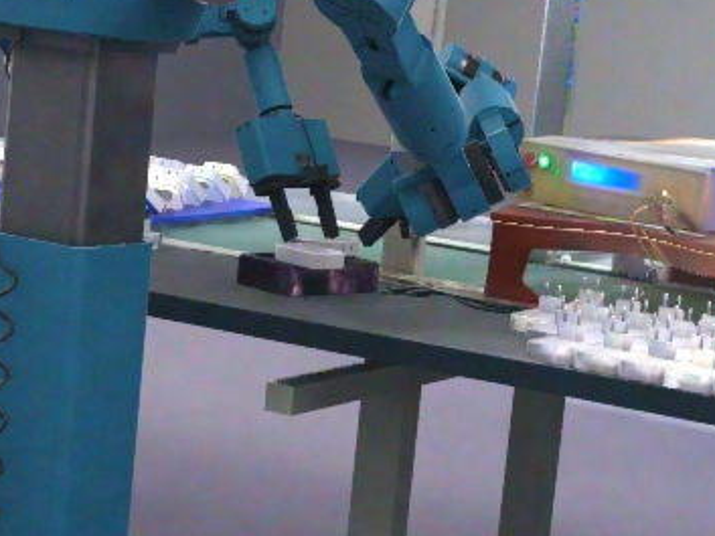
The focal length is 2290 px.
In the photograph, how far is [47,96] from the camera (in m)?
2.548

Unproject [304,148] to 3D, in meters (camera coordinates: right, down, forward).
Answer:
(-0.072, -0.163, 3.131)

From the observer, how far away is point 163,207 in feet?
11.812

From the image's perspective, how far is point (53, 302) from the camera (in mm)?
2551

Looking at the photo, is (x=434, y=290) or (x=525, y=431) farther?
(x=525, y=431)

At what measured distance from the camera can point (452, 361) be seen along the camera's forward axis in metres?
2.744

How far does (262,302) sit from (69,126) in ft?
1.625

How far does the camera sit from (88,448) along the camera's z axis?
8.521ft

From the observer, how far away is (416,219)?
2625 millimetres

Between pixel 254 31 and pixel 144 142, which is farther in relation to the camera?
pixel 254 31

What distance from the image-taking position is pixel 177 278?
3.073 m

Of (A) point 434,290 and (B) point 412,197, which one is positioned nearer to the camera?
(B) point 412,197

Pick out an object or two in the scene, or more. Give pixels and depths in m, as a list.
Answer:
- white adapter (308, 253): 2.979 m

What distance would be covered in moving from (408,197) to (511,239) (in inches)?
20.91

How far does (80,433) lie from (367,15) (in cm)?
60.4

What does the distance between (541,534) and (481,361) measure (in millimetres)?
994

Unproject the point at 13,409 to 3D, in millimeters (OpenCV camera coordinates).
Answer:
(-388, 160, 2595)

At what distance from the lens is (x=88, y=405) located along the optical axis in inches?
101.77
